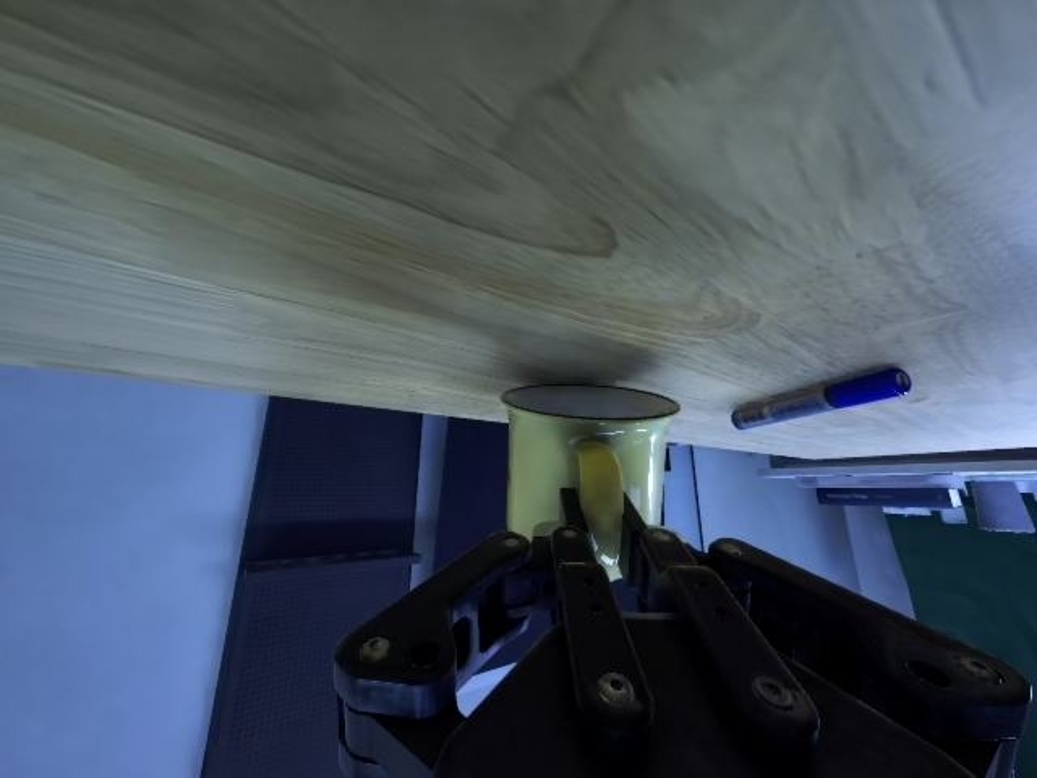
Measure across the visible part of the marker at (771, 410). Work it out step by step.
Physical span ≈ 8.4 cm
Endpoints: (730, 419), (831, 397)
Span in the image = √((831 - 730)² + (419 - 397)²) = 103 px
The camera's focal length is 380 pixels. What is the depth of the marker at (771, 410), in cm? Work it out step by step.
Distance = focal length × physical span / span in the image = 380 × 8.4 / 103 = 31.0 cm
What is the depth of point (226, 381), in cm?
24.6
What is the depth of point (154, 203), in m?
0.094
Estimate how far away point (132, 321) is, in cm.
15.9
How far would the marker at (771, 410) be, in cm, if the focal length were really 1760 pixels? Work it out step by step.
Distance = focal length × physical span / span in the image = 1760 × 8.4 / 103 = 143.5 cm
